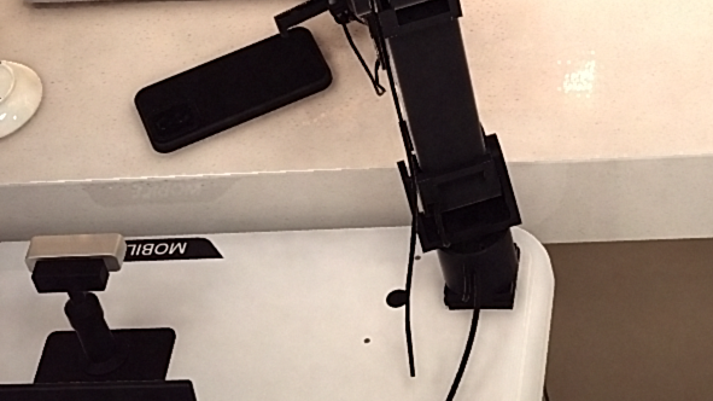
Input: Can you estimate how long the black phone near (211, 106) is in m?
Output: 0.16
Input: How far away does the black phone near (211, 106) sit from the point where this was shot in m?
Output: 1.99
